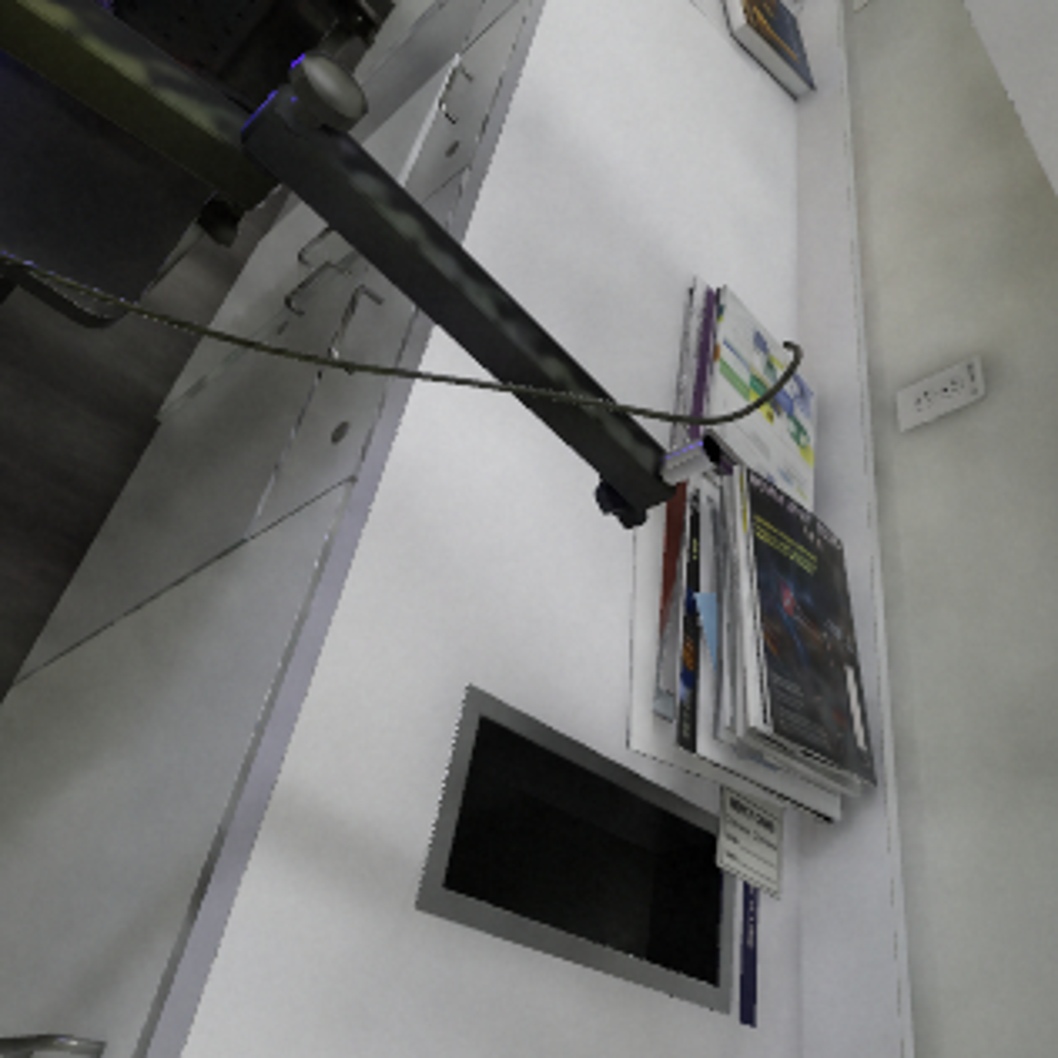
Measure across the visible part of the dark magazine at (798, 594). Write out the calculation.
True size ≈ 27.6 cm
Endpoints: (784, 492), (823, 759)
Size in the image = √((823 − 784)² + (759 − 492)²) = 270 px
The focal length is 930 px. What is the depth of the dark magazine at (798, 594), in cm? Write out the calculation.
Depth = focal length × true size / size in the image = 930 × 27.6 / 270 = 95.1 cm
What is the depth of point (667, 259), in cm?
119.9
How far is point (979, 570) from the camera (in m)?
1.045
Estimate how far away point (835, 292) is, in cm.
144.6
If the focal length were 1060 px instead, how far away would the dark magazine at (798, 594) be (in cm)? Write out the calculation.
Depth = focal length × true size / size in the image = 1060 × 27.6 / 270 = 108.4 cm
